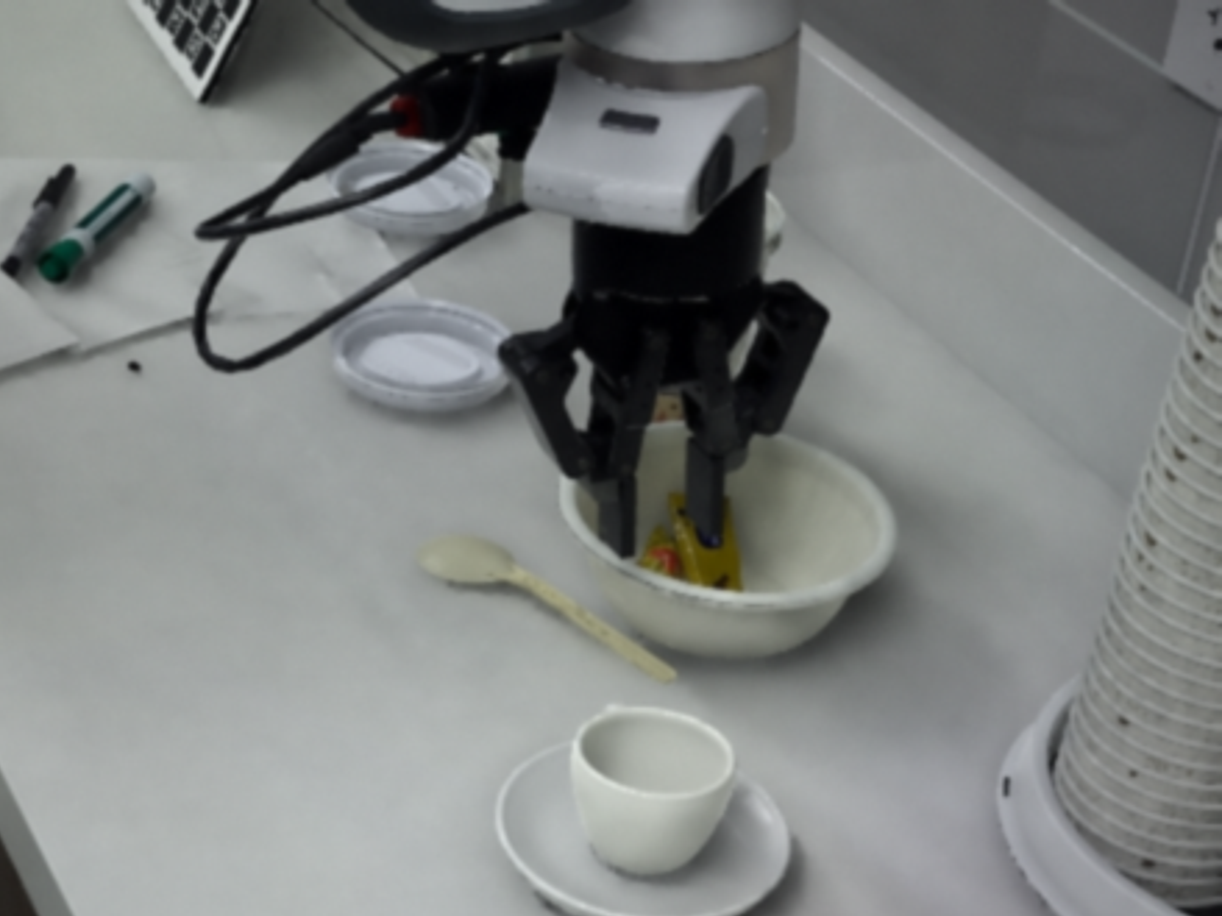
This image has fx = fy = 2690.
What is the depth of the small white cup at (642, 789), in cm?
104.5
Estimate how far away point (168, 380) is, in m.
1.372
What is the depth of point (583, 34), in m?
0.971
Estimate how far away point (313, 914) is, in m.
1.034
